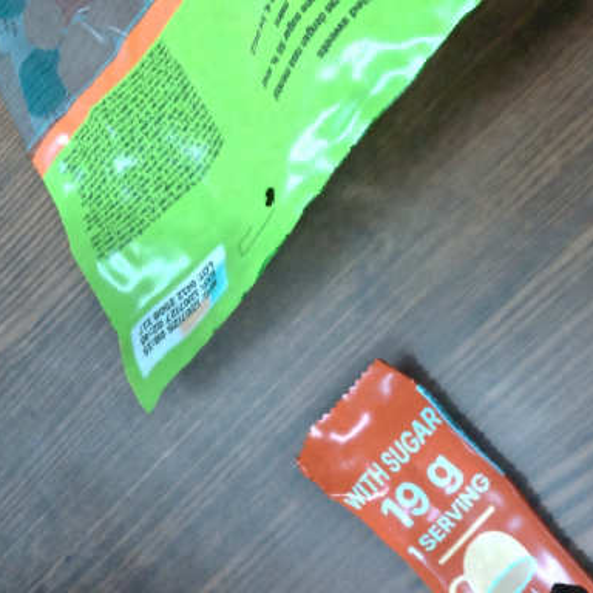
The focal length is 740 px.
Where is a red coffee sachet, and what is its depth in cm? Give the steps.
Pixel: (385, 426)
Edge pixels: (407, 562), (498, 466)
Apparent span = sqrt((498 - 407)**2 + (562 - 466)**2) = 132 px
Actual span ~ 3.2 cm
Distance = focal length * actual span / apparent span = 740 * 3.2 / 132 = 17.9 cm
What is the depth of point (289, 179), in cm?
17.1
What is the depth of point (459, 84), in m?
0.18
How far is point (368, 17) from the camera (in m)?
0.16
